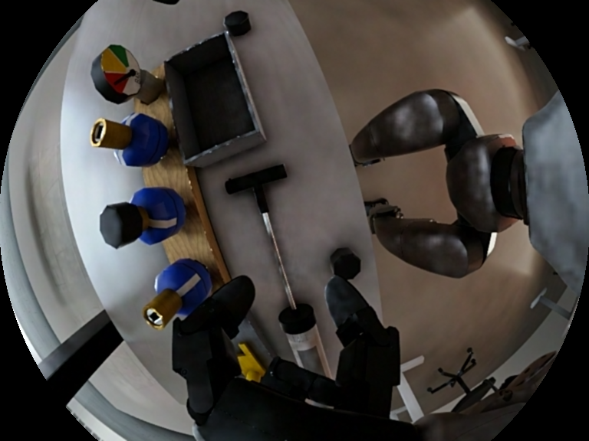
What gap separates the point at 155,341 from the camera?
0.237 meters

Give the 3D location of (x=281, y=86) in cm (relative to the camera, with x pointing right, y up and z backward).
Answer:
(-1.4, 13.7, -17.6)

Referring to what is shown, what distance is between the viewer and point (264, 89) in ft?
0.578

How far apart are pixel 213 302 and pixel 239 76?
168 mm

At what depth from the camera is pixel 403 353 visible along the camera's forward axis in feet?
3.730

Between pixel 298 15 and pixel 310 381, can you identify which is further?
pixel 298 15

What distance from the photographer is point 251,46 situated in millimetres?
165

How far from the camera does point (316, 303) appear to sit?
0.716 feet

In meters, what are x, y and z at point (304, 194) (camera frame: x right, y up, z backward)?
(0.010, 0.025, -0.196)

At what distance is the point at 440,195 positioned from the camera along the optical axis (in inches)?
36.55

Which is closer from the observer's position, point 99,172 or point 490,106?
point 99,172

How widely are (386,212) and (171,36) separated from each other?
2.040 feet

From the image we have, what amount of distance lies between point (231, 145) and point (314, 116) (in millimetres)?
87

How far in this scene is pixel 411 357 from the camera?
1151mm

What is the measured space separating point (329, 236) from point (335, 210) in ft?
0.092

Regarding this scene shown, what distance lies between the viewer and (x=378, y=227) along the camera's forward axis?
1.641 feet
